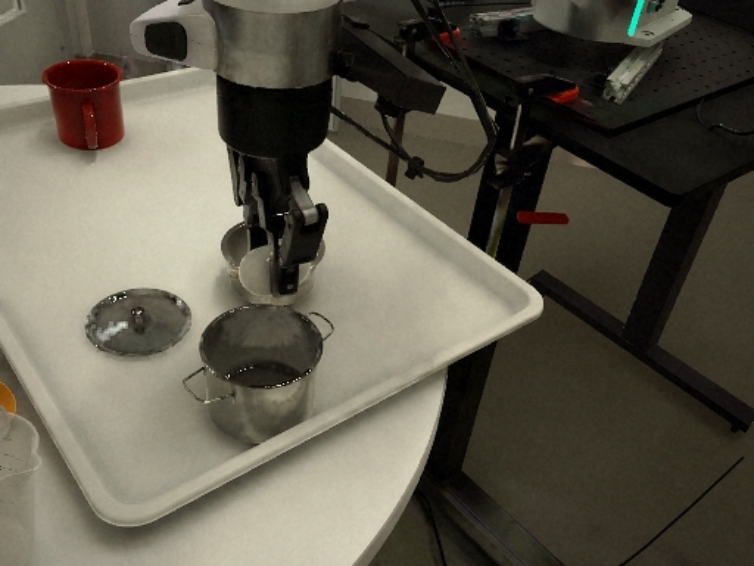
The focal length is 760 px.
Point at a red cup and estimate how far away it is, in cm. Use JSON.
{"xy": [74, 86], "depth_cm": 95.3}
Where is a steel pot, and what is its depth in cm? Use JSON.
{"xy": [251, 379], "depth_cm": 66.0}
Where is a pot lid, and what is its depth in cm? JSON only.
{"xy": [158, 323], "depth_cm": 70.2}
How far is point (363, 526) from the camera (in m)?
0.563
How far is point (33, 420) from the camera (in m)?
0.610
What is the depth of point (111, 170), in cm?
90.4
